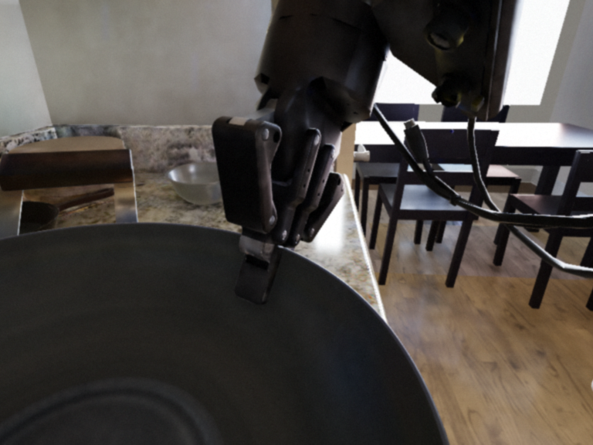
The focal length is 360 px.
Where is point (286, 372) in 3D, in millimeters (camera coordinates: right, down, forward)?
(-6, 80, 191)

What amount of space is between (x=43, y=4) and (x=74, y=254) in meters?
0.732

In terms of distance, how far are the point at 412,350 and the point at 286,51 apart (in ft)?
5.286

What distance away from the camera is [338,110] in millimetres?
217

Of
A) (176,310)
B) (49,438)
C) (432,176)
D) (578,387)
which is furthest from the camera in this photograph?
(578,387)

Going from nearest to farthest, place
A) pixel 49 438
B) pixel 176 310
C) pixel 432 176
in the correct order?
pixel 49 438 < pixel 176 310 < pixel 432 176

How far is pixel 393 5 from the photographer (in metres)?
0.172

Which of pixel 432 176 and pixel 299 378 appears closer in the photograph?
pixel 299 378

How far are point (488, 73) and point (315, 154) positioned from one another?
98 millimetres

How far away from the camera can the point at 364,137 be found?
195.7cm

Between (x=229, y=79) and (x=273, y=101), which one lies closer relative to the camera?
(x=273, y=101)

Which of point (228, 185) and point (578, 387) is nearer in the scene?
point (228, 185)

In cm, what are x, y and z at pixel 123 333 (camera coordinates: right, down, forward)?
(-10.8, 6.9, 21.9)

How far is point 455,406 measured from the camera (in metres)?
1.325

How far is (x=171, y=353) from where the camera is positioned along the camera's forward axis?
212mm

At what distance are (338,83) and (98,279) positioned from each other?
191 mm

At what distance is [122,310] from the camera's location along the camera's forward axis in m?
0.227

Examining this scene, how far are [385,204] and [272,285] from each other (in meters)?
1.856

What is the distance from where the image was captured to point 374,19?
7.51 inches

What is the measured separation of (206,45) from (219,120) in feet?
2.057

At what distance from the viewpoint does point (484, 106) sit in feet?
0.736

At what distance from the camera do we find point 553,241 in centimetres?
169.4

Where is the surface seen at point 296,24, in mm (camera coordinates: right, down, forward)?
(0, -104, 188)
